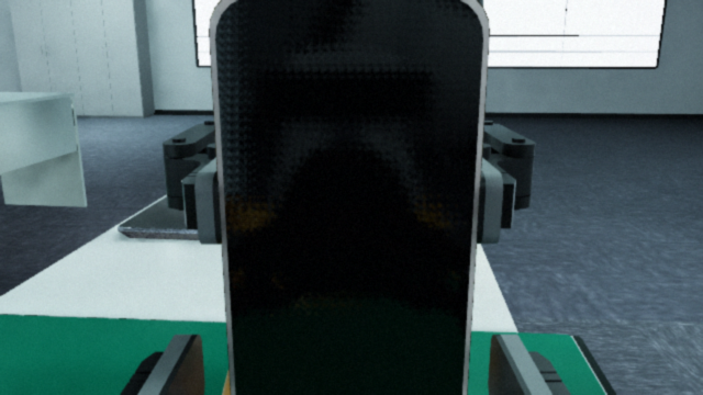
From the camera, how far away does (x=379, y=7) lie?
149 millimetres

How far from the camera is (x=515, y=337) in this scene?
6.40 inches

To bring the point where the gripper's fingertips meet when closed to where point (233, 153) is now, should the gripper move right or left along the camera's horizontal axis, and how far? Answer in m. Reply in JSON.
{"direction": "left", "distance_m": 0.031}

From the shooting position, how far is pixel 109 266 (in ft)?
2.546

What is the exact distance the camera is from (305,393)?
178 mm

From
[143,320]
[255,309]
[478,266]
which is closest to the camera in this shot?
[255,309]

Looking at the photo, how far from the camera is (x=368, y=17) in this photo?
0.149 meters

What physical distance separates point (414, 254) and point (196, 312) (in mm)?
525

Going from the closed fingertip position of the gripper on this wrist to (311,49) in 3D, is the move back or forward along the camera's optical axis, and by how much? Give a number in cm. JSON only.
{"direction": "back", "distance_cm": 2.5}

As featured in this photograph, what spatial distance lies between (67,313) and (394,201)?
59.3 cm

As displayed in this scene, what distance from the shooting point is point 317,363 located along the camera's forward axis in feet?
0.576

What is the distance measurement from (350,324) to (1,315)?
60.1cm

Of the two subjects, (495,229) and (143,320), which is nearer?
(495,229)

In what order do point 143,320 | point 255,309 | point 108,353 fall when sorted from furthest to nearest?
point 143,320
point 108,353
point 255,309

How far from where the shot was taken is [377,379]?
17.7 cm

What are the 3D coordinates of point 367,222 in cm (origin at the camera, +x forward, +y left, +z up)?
(16.4, -0.5, -0.7)

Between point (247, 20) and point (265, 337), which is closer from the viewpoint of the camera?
point (247, 20)

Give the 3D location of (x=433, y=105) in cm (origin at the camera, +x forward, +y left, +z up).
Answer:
(15.5, -2.2, 2.5)

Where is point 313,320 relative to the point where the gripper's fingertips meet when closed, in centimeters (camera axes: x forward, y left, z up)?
(-0.4, 1.0, 1.1)

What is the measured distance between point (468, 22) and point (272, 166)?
0.065m

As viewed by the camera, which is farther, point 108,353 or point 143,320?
point 143,320

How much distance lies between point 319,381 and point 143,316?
1.673ft

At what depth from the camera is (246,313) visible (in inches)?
6.73

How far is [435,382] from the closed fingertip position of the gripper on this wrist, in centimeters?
2.9

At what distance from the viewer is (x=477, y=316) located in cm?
63.2

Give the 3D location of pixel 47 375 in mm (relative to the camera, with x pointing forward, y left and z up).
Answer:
(512, 272, -160)

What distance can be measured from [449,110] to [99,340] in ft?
1.737
